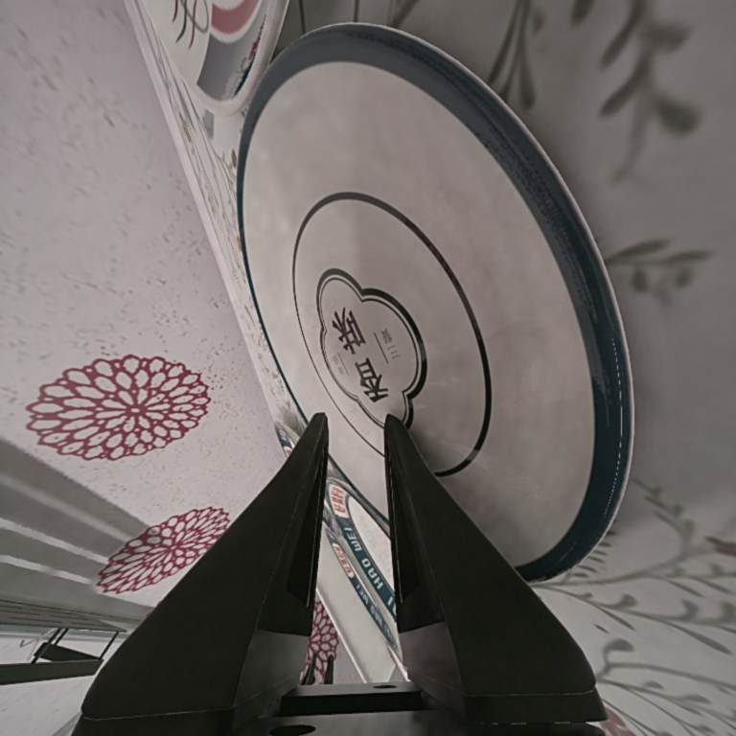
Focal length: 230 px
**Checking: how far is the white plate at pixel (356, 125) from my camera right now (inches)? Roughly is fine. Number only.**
2

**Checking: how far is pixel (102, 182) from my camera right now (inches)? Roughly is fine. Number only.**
8

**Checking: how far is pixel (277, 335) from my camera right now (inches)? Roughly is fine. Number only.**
6

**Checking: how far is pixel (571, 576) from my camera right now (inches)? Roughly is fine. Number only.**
3

